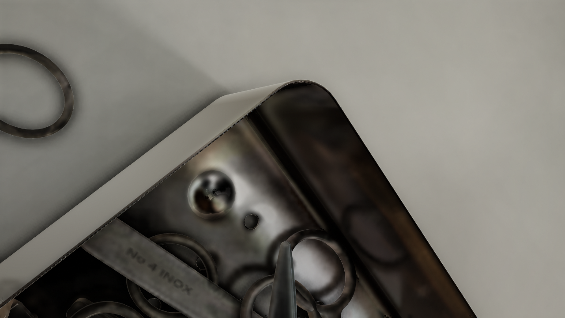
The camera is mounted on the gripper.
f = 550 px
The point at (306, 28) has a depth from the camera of 185 mm.
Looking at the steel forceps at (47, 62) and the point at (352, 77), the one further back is the point at (352, 77).
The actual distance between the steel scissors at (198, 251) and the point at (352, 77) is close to 80 mm.
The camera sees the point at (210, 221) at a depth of 173 mm.
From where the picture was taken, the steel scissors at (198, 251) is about 168 mm away.
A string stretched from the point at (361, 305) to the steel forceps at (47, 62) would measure 130 mm.
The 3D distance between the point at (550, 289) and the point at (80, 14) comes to 212 mm.
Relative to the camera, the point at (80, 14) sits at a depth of 159 mm.
